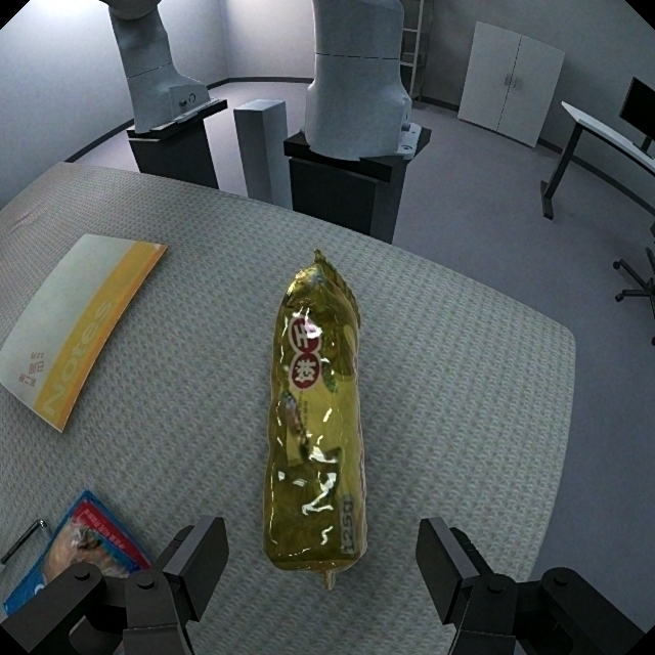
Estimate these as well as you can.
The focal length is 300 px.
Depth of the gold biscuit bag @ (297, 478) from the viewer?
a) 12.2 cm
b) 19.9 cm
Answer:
a)
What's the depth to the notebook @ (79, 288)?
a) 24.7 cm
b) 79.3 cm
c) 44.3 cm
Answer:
a)
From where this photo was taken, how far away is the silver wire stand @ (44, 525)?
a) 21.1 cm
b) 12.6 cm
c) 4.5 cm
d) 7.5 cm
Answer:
b)
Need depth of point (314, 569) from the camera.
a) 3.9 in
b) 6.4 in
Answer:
a)
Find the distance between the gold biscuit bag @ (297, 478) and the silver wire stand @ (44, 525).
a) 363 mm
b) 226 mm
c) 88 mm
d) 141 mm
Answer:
b)
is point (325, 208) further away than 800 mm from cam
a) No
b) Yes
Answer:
a)
